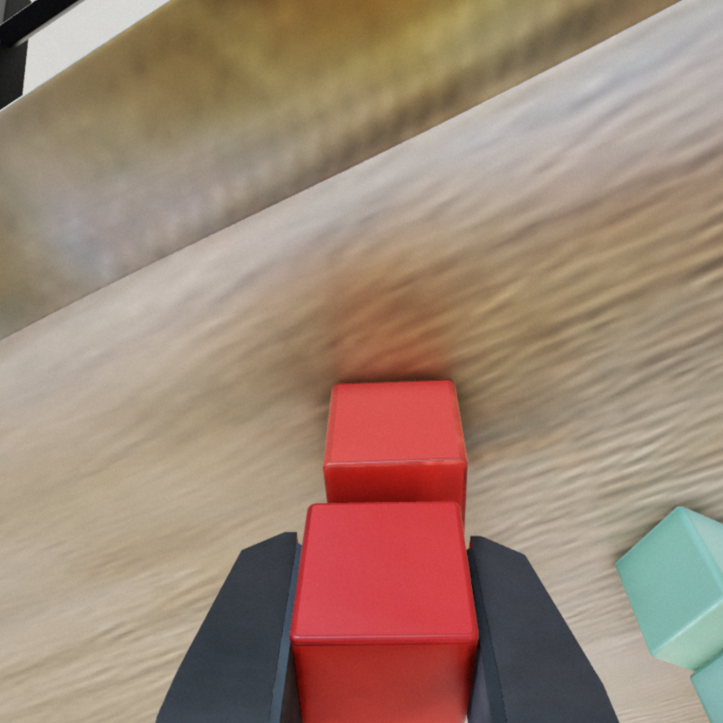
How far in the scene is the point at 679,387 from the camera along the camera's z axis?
141 mm

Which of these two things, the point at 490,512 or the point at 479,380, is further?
the point at 490,512

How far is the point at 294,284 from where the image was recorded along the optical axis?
12.9 centimetres

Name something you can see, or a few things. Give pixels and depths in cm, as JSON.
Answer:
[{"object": "red cube", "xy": [402, 590], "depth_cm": 9.7}, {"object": "long green block", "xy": [689, 588], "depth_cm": 14.6}]

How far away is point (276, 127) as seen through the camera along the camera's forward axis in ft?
0.353

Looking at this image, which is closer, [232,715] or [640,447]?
[232,715]

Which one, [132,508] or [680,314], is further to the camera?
[132,508]

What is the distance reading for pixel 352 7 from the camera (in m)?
0.098

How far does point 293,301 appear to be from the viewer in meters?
0.131

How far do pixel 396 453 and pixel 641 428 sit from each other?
0.070 meters

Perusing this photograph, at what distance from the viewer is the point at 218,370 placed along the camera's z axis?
5.56 inches

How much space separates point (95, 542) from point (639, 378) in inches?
6.12

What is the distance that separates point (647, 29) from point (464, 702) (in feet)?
0.392

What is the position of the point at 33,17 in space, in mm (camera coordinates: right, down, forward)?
(-340, -358, 633)

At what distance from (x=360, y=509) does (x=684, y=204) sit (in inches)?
3.49

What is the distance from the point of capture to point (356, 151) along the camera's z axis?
0.109 m

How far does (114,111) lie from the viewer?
0.107 m

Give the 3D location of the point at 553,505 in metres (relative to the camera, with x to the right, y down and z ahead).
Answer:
(0.053, 0.040, 0.162)
